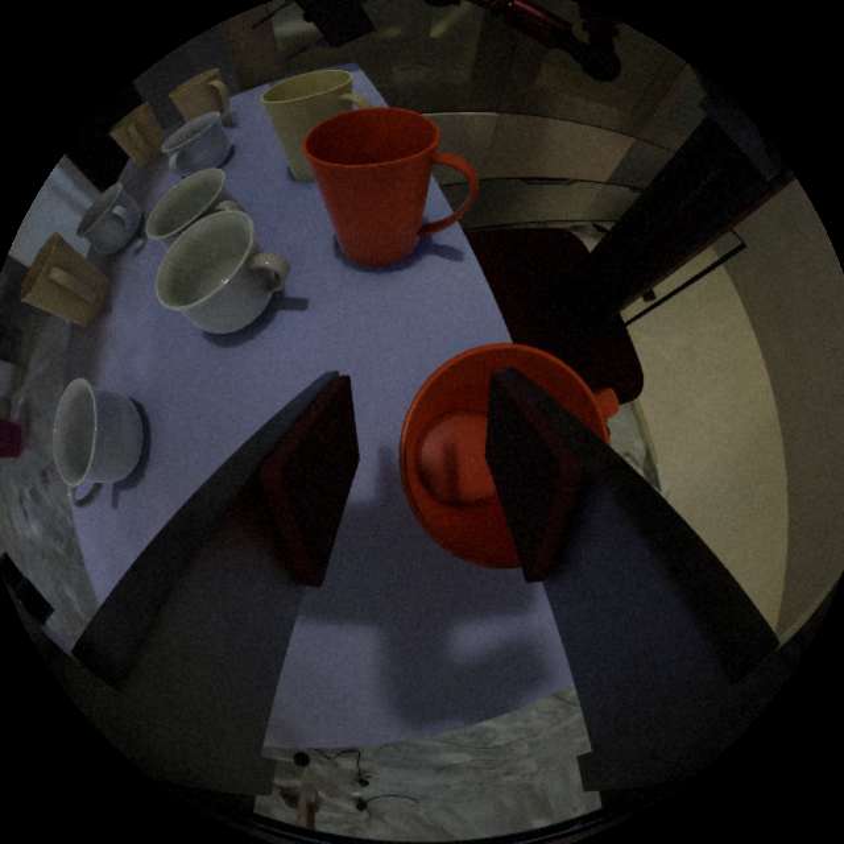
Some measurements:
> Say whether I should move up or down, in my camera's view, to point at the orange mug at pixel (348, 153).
up
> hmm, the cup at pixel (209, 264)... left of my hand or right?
left
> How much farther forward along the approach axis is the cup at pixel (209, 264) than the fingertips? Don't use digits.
one hundred fifty-nine millimetres
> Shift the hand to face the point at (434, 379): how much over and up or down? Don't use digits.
five millimetres right / zero millimetres up
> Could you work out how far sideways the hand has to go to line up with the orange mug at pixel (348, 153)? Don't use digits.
fifty-two millimetres left
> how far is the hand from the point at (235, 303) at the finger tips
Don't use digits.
one hundred seventy-four millimetres
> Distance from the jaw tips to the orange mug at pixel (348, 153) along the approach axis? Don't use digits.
one hundred fifty-eight millimetres
